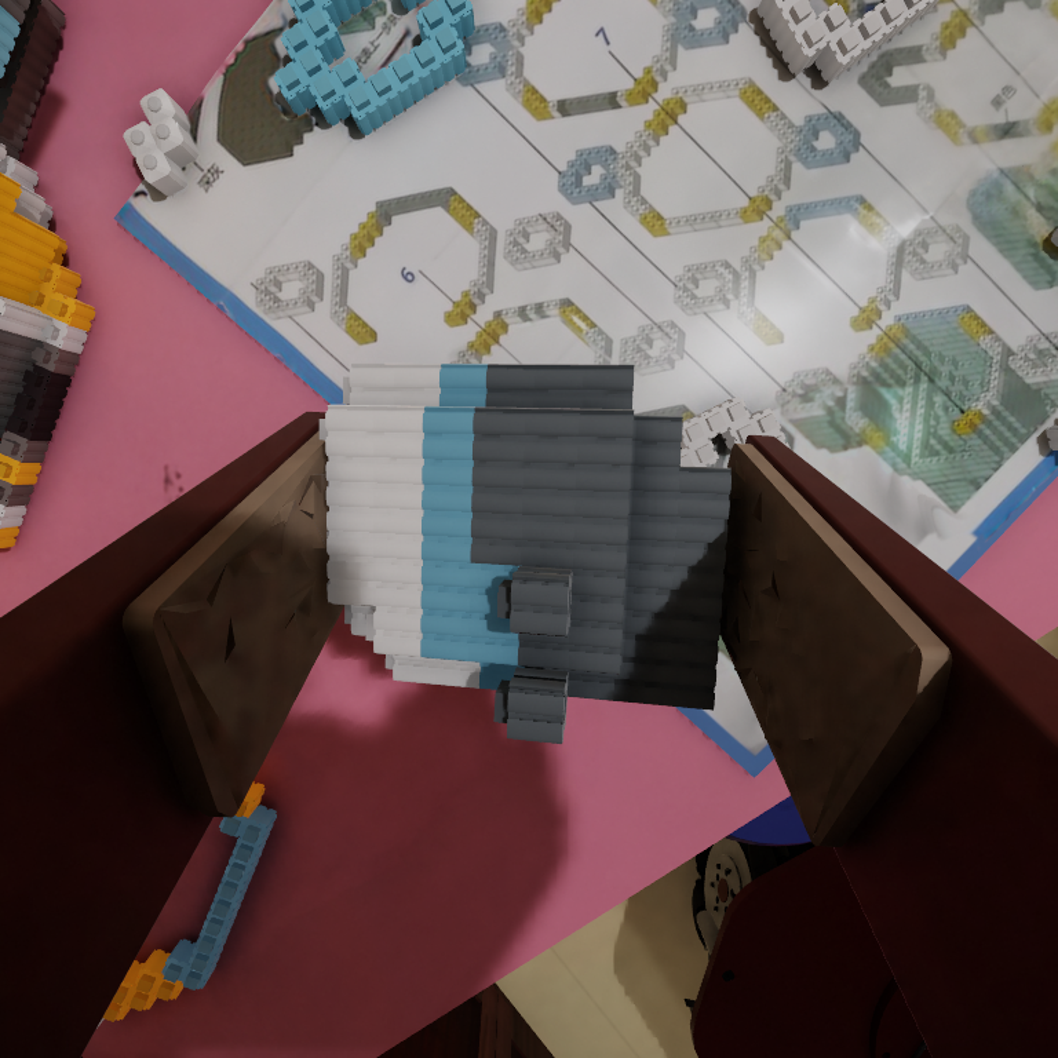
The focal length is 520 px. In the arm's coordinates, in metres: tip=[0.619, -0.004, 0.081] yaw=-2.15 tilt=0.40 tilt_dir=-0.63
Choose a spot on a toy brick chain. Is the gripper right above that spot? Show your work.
Toy brick chain: at (391, 84)
Where the gripper would land: (527, 488)
Error right in the picture ≈ -0.034 m
Error up in the picture ≈ 0.087 m
Picture right, in the arm's axes = (cos(yaw), sin(yaw)) = (cos(-2.15), sin(-2.15)) = (-0.547, -0.837)
Picture up, in the arm's axes = (-sin(yaw), cos(yaw)) = (0.837, -0.547)
Move = error right × picture right + error up × picture up = -0.034 × (-0.547, -0.837) + 0.087 × (0.837, -0.547) = (0.091, -0.019) m
Goal = tip + move = (0.619, -0.004) + (0.091, -0.019) = (0.710, -0.023) m
Distance to move = √(0.091² + (-0.019)²) = 0.093 m
Lined up (within 0.02 m)? 0.093 ≥ 0.02, so no
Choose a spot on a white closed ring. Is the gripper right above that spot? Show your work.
White closed ring: at (832, 42)
Where the gripper would land: (527, 488)
Error right in the picture ≈ 0.063 m
Error up in the picture ≈ 0.102 m
Picture right, in the arm's axes = (cos(yaw), sin(yaw)) = (cos(-2.15), sin(-2.15)) = (-0.547, -0.837)
Picture up, in the arm's axes = (-sin(yaw), cos(yaw)) = (0.837, -0.547)
Move = error right × picture right + error up × picture up = 0.063 × (-0.547, -0.837) + 0.102 × (0.837, -0.547) = (0.051, -0.109) m
Goal = tip + move = (0.619, -0.004) + (0.051, -0.109) = (0.670, -0.113) m
Distance to move = √(0.051² + (-0.109)²) = 0.120 m
Lined up (within 0.02 m)? 0.120 ≥ 0.02, so no
